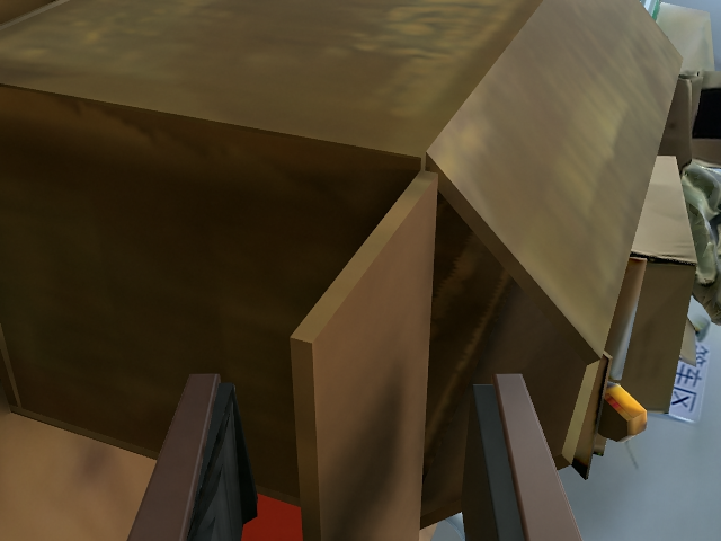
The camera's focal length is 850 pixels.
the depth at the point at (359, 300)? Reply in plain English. The camera is 3.9 inches from the point at (359, 300).
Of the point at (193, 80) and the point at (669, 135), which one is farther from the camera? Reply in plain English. I think the point at (669, 135).
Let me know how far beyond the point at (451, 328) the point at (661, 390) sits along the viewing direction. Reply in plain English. The point at (661, 390) is farther by 61.1 inches.
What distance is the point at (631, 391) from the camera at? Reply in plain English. Close to 69.8 inches.
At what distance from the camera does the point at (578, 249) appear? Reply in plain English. Maybe 5.5 inches.
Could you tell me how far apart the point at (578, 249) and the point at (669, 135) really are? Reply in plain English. Around 76.0 inches, point to point.
